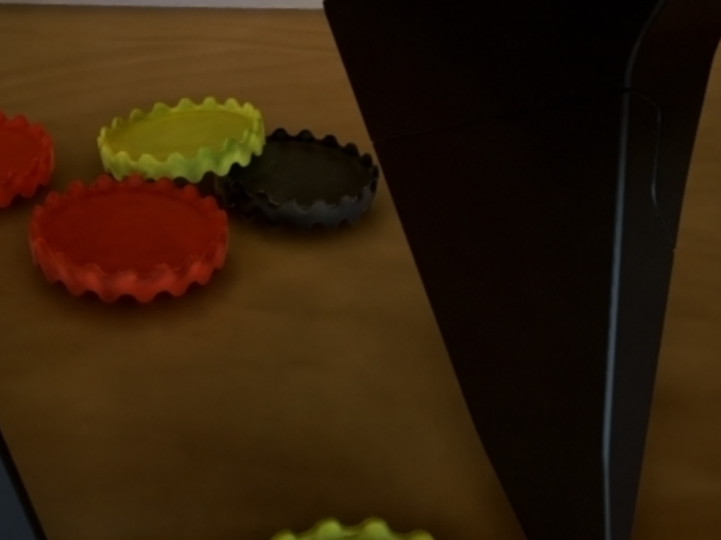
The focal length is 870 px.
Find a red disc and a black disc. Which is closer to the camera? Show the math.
Red disc: pixel (115, 258), depth ~ 13.7 cm
Black disc: pixel (315, 168), depth ~ 17.2 cm
Compare the depths: 13.7 < 17.2
Answer: red disc
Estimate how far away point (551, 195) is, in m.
0.09
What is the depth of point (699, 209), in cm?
18.9
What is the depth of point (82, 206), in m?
0.15
